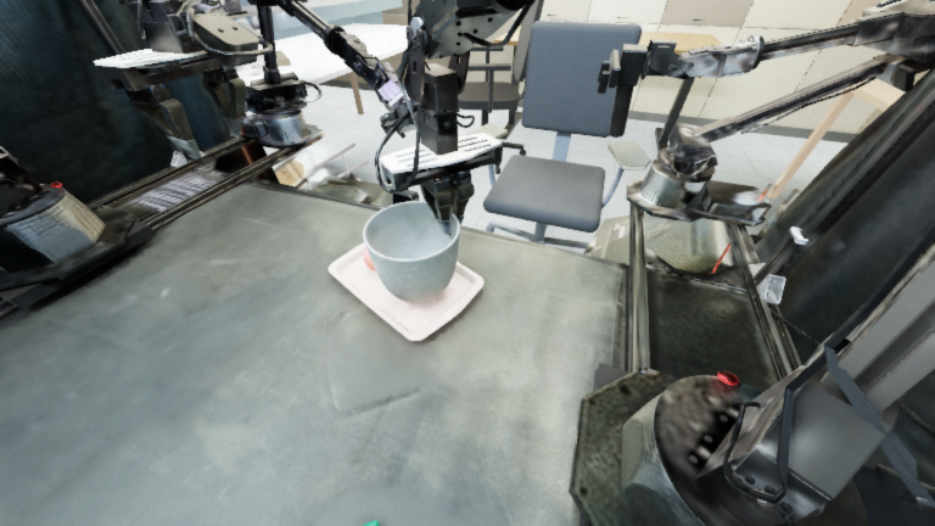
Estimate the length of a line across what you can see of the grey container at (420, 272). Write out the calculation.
Real span ≈ 14.3 cm
Edges: (400, 203), (437, 296)
Span in pixels = √((437 - 400)² + (296 - 203)²) = 100 px
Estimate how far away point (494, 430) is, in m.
0.34
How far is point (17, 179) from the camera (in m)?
0.47
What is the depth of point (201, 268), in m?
0.53
